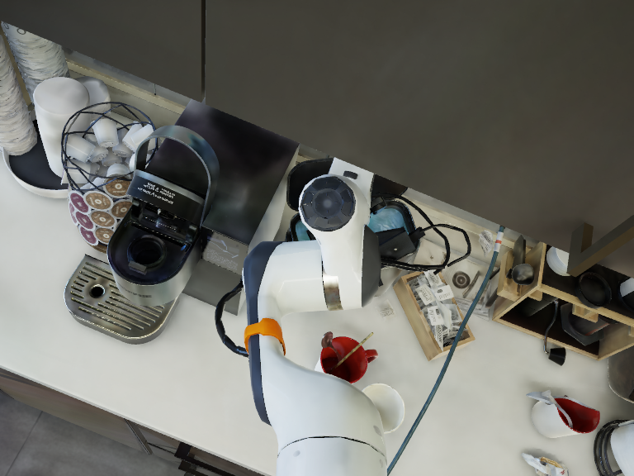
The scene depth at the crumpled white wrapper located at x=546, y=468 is 108.8 cm.
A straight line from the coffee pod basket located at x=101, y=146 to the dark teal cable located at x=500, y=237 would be 77.2 cm long.
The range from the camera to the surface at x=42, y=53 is 103.9 cm.
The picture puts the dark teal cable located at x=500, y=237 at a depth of 107.5 cm.
